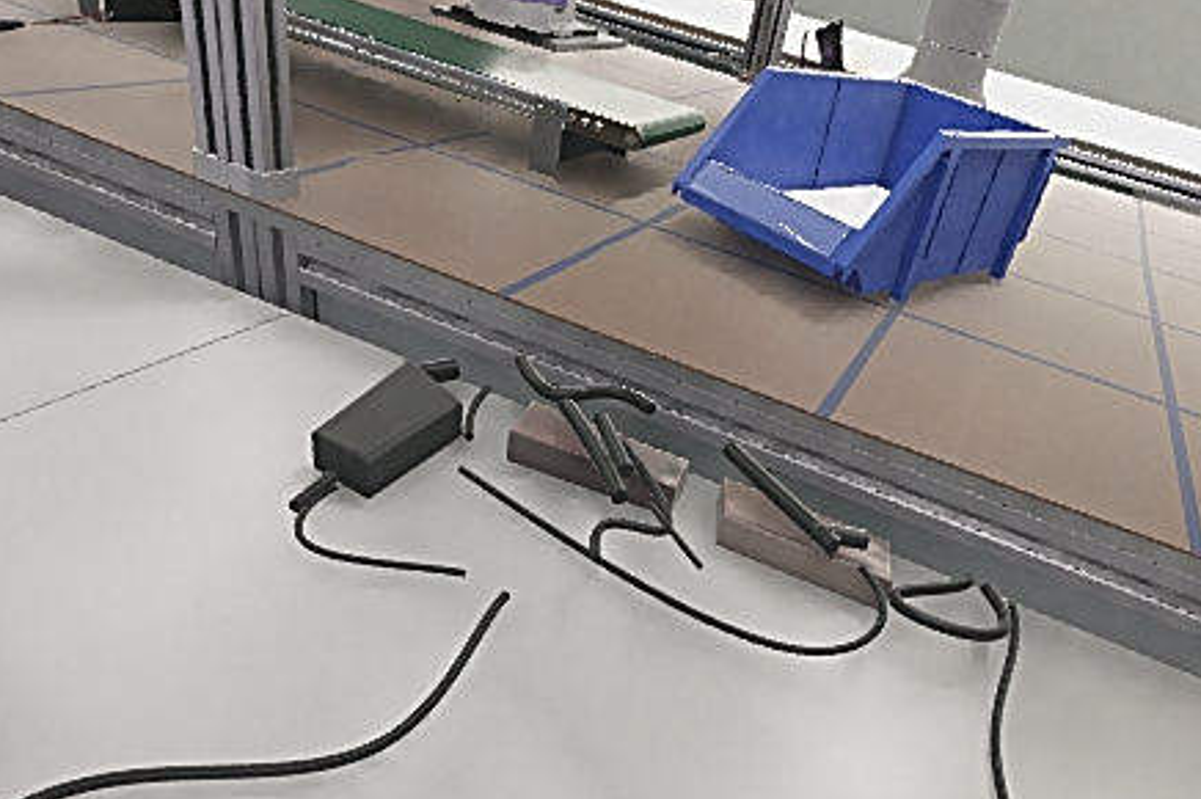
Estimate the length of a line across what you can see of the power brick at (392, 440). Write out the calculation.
True size ~ 5.7 cm
Opposite edges: (359, 396), (412, 467)
Apparent size = sqrt((412 - 359)**2 + (467 - 396)**2) = 89 px
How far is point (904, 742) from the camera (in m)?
0.44
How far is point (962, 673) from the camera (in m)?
0.49
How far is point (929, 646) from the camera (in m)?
0.51
